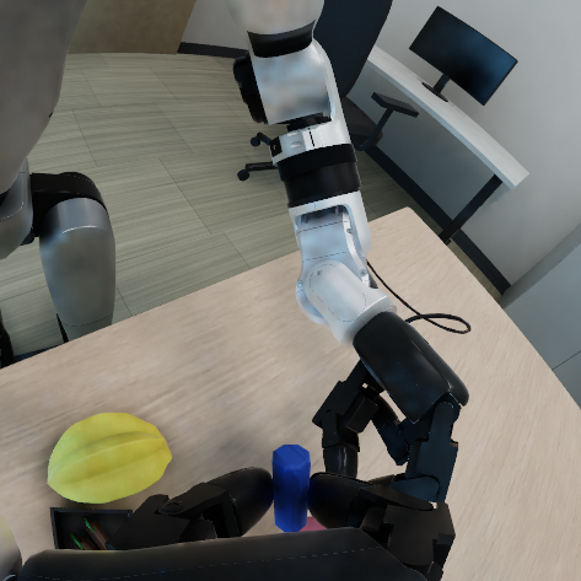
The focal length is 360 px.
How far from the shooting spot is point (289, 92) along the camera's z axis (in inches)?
9.06

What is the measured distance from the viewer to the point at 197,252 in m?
1.285

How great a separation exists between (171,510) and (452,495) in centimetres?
38.3

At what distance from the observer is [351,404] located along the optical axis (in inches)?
8.96

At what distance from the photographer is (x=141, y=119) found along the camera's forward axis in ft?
5.219

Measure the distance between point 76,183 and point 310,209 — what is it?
283mm

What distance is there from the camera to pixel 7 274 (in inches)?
34.56

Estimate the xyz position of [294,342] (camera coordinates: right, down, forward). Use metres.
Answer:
(0.004, 0.057, 0.395)

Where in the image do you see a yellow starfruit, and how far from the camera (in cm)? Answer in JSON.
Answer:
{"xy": [141, 456], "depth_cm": 21.9}

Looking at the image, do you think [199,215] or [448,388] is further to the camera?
[199,215]

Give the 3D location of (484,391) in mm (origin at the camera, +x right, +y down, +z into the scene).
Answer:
(295, 164, 482)

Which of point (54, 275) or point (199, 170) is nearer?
point (54, 275)

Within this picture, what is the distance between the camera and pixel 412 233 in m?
0.658

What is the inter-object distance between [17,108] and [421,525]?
239 millimetres

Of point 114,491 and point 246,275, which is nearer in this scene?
point 114,491

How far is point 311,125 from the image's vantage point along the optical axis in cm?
24.0

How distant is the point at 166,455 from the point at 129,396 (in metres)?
0.072

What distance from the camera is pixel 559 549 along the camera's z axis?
34.2 centimetres
